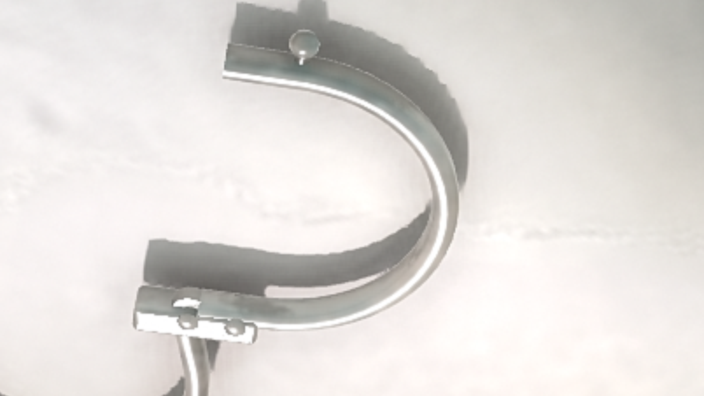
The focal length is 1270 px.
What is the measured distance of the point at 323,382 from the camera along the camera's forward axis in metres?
0.179

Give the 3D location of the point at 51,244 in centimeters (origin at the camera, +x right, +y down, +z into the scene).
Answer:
(-3.9, 0.6, 16.5)

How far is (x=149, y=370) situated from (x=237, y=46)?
5.6 cm

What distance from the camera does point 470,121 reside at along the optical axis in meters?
0.152

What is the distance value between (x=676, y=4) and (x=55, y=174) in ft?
0.253

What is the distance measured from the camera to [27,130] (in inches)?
6.07

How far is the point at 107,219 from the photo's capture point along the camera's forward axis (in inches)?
6.39

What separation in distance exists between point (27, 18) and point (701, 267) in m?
0.089

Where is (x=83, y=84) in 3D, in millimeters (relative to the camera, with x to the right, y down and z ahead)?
(-31, -13, 150)

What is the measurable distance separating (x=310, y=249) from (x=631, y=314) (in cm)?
4.4

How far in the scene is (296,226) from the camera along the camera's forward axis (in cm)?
16.3

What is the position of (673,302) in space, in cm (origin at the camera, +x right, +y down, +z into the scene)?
(4.3, 1.4, 16.9)

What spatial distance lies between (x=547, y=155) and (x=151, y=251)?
52mm

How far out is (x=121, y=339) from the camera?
0.572 ft

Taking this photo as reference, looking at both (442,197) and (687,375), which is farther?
(687,375)

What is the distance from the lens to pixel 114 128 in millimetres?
154

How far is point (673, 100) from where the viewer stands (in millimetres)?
149

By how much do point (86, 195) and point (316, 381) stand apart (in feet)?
0.140

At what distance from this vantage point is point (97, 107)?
0.498 feet

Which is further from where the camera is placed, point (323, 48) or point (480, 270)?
point (480, 270)
